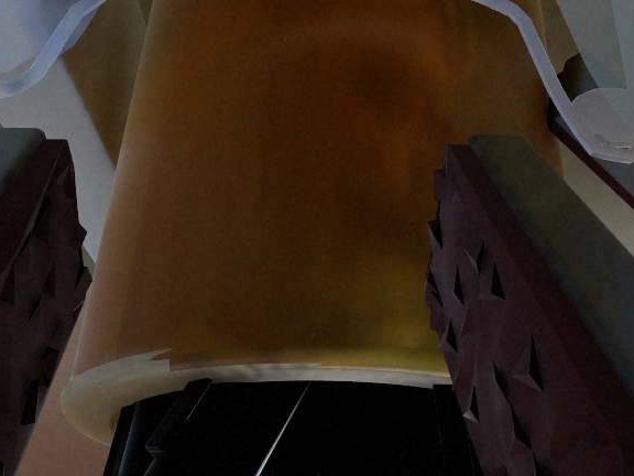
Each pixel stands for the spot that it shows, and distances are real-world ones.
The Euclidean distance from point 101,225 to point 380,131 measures 104 mm.
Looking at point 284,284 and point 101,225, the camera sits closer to point 284,284.
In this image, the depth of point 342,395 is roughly 155 mm.
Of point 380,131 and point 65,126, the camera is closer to point 380,131.
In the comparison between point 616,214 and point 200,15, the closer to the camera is point 200,15.
